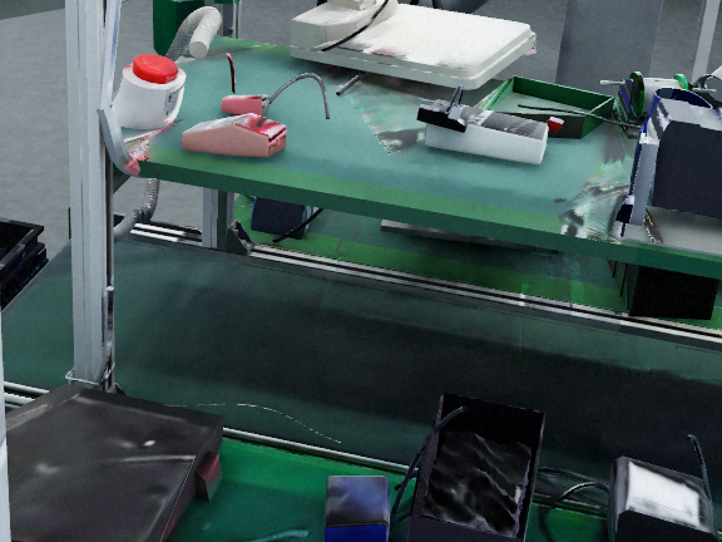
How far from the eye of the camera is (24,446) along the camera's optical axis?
5.608 feet

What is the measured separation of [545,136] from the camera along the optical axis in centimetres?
180.7

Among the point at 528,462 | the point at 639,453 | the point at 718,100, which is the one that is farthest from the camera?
the point at 718,100

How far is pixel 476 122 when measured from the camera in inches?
70.97

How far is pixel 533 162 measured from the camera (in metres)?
1.800

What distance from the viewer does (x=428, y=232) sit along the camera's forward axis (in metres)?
2.389

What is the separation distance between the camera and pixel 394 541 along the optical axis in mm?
1704

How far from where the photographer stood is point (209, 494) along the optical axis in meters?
1.738

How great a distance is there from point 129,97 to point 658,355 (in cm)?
87.3

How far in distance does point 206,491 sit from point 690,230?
642 millimetres

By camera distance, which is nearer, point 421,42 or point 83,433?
point 83,433

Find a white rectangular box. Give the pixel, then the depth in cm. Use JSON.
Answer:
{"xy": [480, 123], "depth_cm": 180.1}

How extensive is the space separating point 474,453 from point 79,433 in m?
0.475

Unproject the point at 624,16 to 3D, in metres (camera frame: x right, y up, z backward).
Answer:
(0.476, 0.458, -2.632)

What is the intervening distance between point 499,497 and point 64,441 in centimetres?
51.7

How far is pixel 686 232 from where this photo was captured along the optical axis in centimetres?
166.4

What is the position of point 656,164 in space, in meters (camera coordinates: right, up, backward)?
(0.332, 0.119, -1.641)

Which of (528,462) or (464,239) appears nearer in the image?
(528,462)
